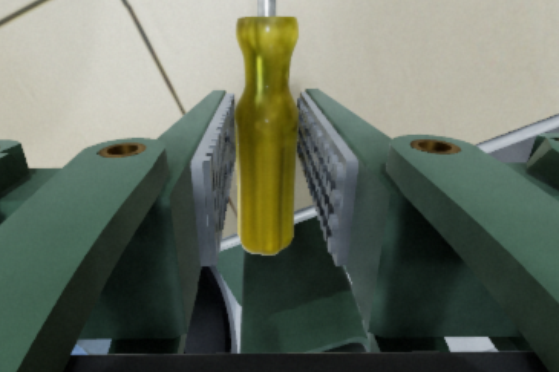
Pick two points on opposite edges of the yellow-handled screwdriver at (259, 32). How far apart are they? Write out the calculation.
True size ≈ 1.9 cm
Edge pixels: (235, 32), (298, 32)
Size in pixels = 298 - 235 = 63 px
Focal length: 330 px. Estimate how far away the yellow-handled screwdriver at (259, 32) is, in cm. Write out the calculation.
Distance from the camera = focal length · true size / size in pixels = 330 · 1.9 / 63 = 10.0 cm
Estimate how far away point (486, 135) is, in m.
0.20
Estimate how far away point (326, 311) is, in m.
0.37
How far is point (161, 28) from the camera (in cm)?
17.1
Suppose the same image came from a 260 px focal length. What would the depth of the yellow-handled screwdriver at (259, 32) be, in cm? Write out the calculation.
Distance from the camera = focal length · true size / size in pixels = 260 · 1.9 / 63 = 7.8 cm
